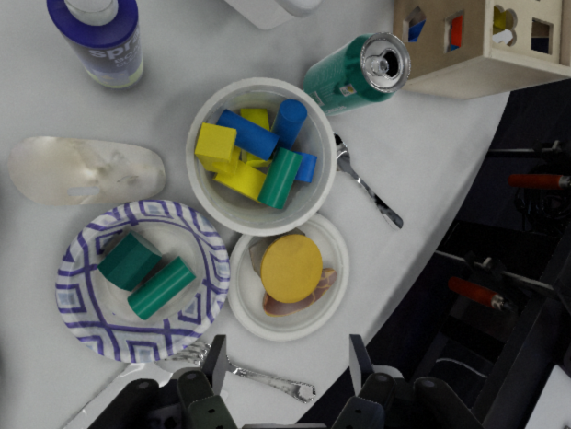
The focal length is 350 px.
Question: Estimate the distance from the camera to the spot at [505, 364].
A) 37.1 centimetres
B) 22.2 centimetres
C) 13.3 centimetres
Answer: A

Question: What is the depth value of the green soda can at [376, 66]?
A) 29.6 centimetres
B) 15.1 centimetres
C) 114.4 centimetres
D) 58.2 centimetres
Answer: A

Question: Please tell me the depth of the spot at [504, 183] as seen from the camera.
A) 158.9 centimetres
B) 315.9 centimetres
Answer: A

